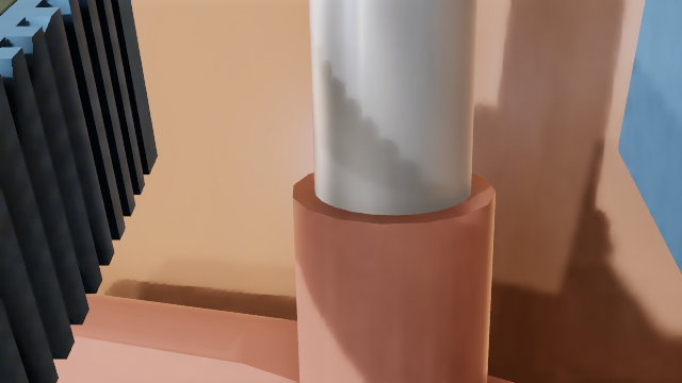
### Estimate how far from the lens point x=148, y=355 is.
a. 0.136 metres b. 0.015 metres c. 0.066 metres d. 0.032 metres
a. 0.136 metres

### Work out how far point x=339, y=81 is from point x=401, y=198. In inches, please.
0.6 inches

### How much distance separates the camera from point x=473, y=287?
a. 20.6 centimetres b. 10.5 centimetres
b. 10.5 centimetres

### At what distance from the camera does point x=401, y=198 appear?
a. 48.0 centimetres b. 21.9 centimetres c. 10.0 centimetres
c. 10.0 centimetres

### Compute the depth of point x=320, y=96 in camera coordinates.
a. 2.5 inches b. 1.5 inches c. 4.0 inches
c. 4.0 inches

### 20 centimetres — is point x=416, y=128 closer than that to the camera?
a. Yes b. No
a. Yes

